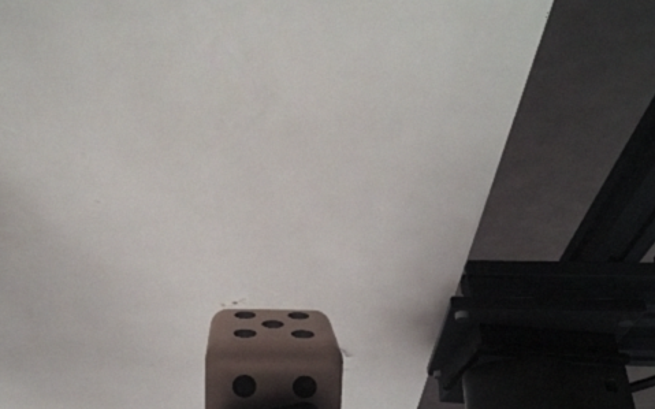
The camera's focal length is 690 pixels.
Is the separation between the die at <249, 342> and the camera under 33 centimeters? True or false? True
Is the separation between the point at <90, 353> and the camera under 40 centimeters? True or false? False
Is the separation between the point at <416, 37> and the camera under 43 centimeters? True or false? True
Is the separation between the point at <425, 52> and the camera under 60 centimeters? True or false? True
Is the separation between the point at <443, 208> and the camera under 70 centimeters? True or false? True
